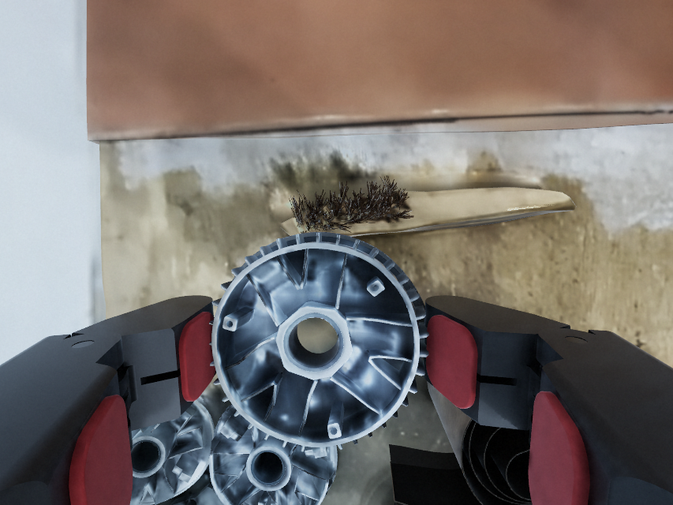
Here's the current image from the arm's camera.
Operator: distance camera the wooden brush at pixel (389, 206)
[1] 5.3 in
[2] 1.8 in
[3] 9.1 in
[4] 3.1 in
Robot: 3
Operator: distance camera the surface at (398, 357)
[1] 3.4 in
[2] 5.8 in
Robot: 2
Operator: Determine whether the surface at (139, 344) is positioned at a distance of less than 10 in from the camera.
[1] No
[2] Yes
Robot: 2
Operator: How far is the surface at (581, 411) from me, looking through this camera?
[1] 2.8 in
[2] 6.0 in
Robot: 1
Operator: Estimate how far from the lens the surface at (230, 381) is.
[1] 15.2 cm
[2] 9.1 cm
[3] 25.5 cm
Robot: 1
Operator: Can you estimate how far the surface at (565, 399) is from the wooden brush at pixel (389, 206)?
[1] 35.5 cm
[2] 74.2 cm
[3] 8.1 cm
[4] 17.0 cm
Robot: 4
